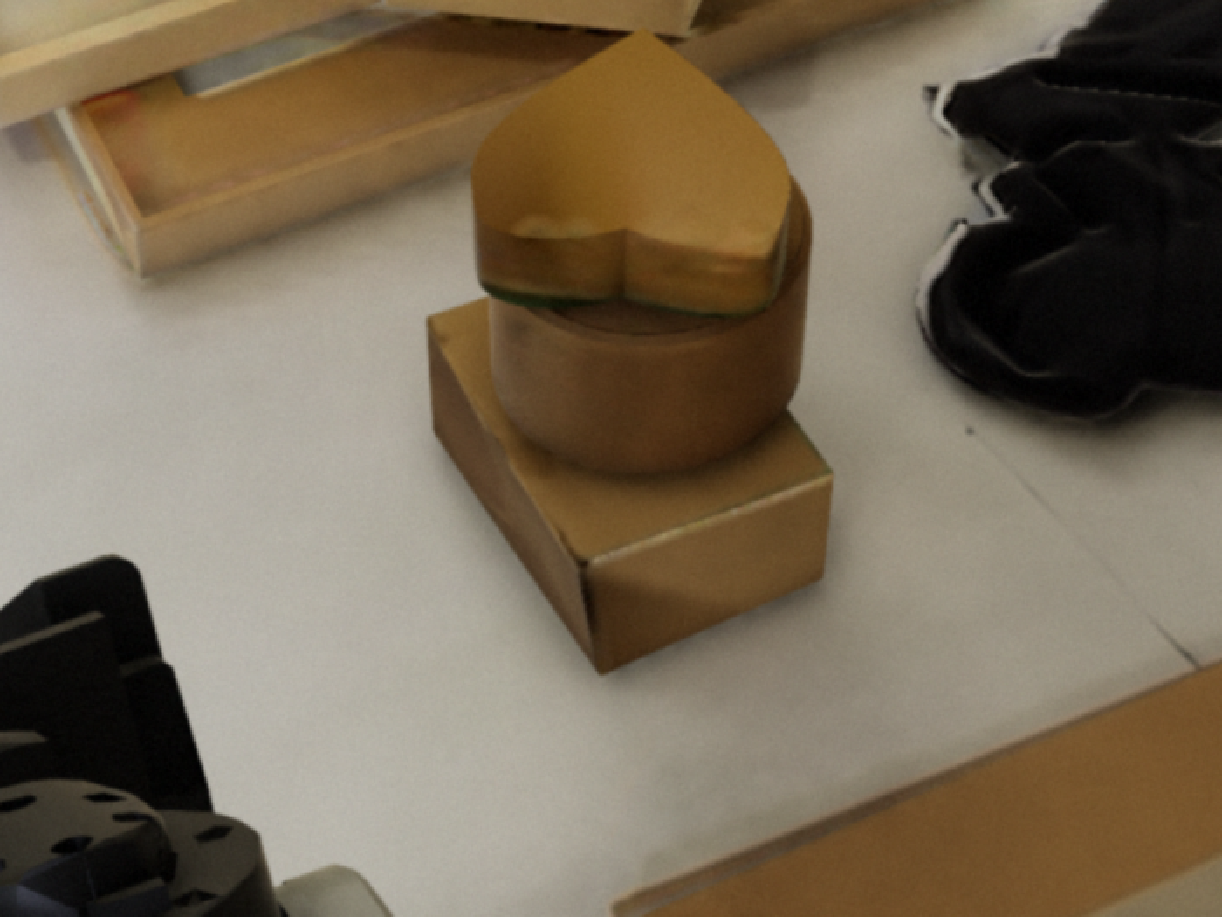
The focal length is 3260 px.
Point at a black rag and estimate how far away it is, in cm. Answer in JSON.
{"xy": [1091, 116], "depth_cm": 95.5}
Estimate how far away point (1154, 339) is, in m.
0.896
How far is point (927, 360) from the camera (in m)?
0.919
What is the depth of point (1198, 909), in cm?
78.4
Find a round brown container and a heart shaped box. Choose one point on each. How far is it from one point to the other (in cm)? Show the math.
Round brown container: pixel (568, 367), depth: about 80.7 cm
Heart shaped box: pixel (655, 282), depth: about 79.2 cm
Offset across the image: about 2.9 cm
Depth offset = 80.7 - 79.2 = 1.5 cm
Distance = sqrt(offset across the image^2 + depth offset^2) = sqrt(2.9^2 + 1.5^2) = 3.3 cm
